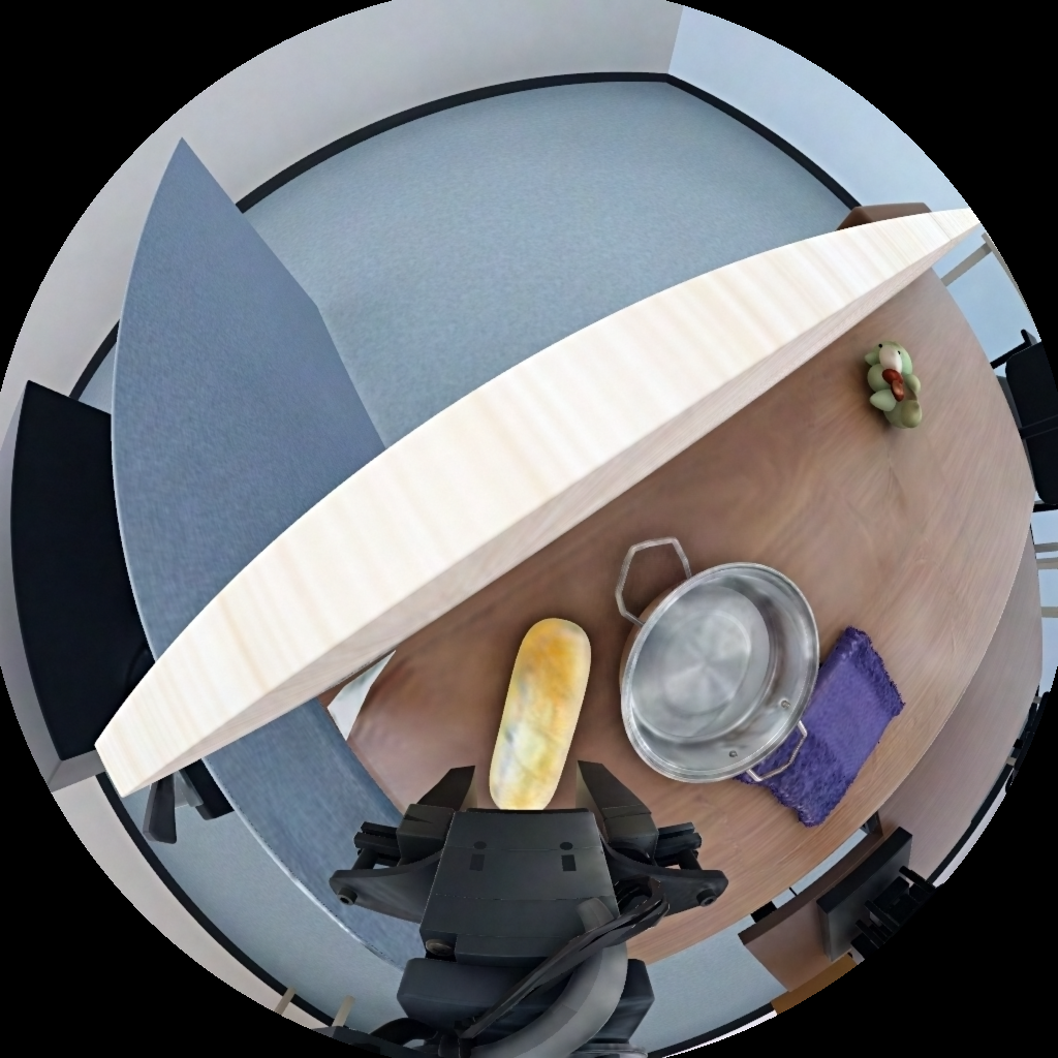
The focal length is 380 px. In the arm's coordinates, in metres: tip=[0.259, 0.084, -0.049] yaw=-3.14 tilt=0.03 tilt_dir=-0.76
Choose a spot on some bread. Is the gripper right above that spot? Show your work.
Bread: pixel (532, 775)
Spot straight below the gripper: (528, 764)
Gap right in the picture ≈ 0.002 m
Gap up in the picture ≈ -0.006 m
Picture right, in the arm's axes = (cos(yaw), sin(yaw)) = (cos(-3.14), sin(-3.14)) = (-1.000, -0.002)
Picture up, in the arm's axes = (-sin(yaw), cos(yaw)) = (0.002, -1.000)
Move = gap right × picture right + gap up × picture up = 0.002 × (-1.000, -0.002) + (-0.006) × (0.002, -1.000) = (-0.002, 0.006) m
Target = tip + move = (0.259, 0.084) + (-0.002, 0.006) = (0.257, 0.090) m
Length of the move = √((-0.002)² + 0.006²) = 0.006 m
Lined up (within 0.02 m)? 0.006 < 0.02, so yes
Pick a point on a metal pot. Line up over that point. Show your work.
Metal pot: pixel (685, 660)
Spot straight below the gripper: (528, 764)
Gap right in the picture ≈ 0.077 m
Gap up in the picture ≈ 0.039 m
Picture right, in the arm's axes = (cos(yaw), sin(yaw)) = (cos(-3.14), sin(-3.14)) = (-1.000, -0.002)
Picture up, in the arm's axes = (-sin(yaw), cos(yaw)) = (0.002, -1.000)
Move = gap right × picture right + gap up × picture up = 0.077 × (-1.000, -0.002) + 0.039 × (0.002, -1.000) = (-0.077, -0.039) m
Target = tip + move = (0.259, 0.084) + (-0.077, -0.039) = (0.182, 0.045) m
Length of the move = √((-0.077)² + (-0.039)²) = 0.086 m
Lined up to begin with (within 0.02 m)? 0.086 ≥ 0.02, so no
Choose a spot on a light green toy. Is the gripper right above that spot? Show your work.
Light green toy: pixel (897, 385)
Spot straight below the gripper: (528, 764)
Gap right in the picture ≈ 0.244 m
Gap up in the picture ≈ 0.197 m
Picture right, in the arm's axes = (cos(yaw), sin(yaw)) = (cos(-3.14), sin(-3.14)) = (-1.000, -0.002)
Picture up, in the arm's axes = (-sin(yaw), cos(yaw)) = (0.002, -1.000)
Move = gap right × picture right + gap up × picture up = 0.244 × (-1.000, -0.002) + 0.197 × (0.002, -1.000) = (-0.244, -0.197) m
Target = tip + move = (0.259, 0.084) + (-0.244, -0.197) = (0.015, -0.113) m
Length of the move = √((-0.244)² + (-0.197)²) = 0.314 m
Lined up (within 0.02 m)? 0.314 ≥ 0.02, so no
